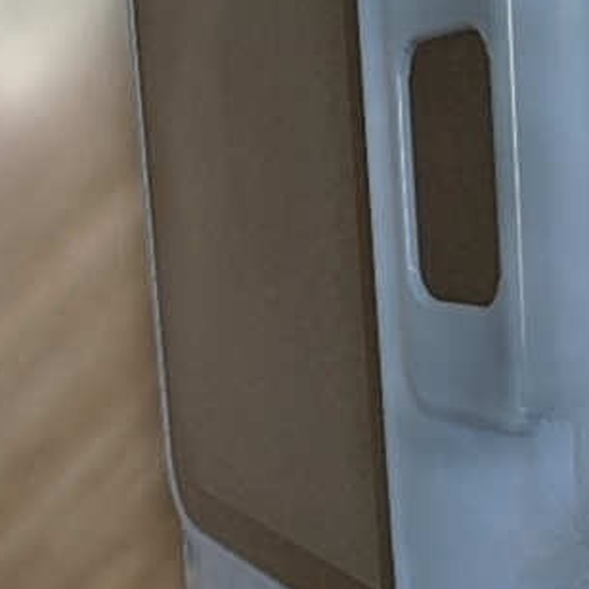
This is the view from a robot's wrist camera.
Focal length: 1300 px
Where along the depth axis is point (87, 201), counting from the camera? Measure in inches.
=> ~4.4 in
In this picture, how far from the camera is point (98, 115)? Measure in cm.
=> ~11.2 cm
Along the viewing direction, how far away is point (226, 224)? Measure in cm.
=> ~8.5 cm
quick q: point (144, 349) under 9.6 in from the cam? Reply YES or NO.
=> YES
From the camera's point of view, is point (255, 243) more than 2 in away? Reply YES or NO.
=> YES
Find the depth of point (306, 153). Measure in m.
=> ~0.071 m
